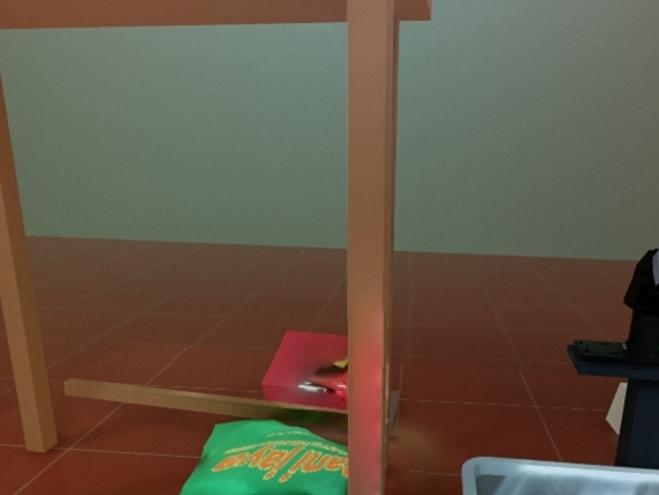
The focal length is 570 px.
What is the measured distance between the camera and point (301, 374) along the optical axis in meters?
1.141

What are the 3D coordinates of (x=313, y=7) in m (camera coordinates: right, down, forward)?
(-0.018, -0.318, 0.819)

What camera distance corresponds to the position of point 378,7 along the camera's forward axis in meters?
0.529

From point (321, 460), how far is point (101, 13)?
72.0 cm

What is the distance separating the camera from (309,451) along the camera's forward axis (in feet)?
2.600

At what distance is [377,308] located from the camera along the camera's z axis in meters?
0.570

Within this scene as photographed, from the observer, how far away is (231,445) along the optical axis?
860 mm

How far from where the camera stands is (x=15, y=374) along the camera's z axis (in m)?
1.006

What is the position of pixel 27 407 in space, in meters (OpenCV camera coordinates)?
(-0.537, 0.290, 1.013)

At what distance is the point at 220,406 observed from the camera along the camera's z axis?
999 mm

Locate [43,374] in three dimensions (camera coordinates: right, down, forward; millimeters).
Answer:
(-511, 232, 1025)

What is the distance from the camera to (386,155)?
55.1 cm

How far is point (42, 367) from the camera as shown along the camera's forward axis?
1023mm

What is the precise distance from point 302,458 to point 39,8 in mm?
736
